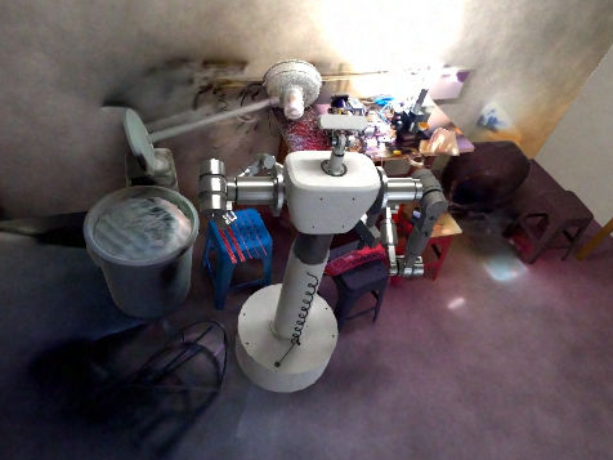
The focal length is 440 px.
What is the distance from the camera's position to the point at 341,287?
7.561 feet

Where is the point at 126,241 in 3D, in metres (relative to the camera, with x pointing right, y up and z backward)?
(-0.864, -0.056, -2.141)

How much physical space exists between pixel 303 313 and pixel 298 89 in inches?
48.18

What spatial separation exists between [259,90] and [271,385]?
5.181 feet

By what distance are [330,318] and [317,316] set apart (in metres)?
0.069

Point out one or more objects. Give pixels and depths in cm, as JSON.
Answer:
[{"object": "dark purplish-brown stool", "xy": [568, 200], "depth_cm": 310.1}, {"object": "red plastic stool", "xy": [433, 241], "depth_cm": 266.0}, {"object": "blue plastic stool", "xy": [220, 285], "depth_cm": 239.6}, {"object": "large grey bin", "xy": [153, 255], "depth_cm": 211.6}]

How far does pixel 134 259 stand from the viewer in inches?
81.88

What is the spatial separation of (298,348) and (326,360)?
0.487 feet

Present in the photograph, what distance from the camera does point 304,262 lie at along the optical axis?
175.9 centimetres

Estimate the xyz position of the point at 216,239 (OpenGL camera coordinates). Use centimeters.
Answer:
(-46.1, -4.6, -229.1)

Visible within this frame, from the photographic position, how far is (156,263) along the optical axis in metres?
2.024

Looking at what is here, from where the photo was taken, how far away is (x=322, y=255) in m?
1.745

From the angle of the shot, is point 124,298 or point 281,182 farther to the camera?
point 124,298

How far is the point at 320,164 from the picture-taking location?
4.882 ft

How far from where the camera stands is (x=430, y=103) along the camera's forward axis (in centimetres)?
250.8

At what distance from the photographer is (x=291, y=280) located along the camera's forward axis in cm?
186.1

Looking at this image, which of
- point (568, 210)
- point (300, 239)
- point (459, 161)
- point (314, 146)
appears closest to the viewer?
point (300, 239)

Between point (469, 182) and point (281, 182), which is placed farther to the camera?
point (469, 182)
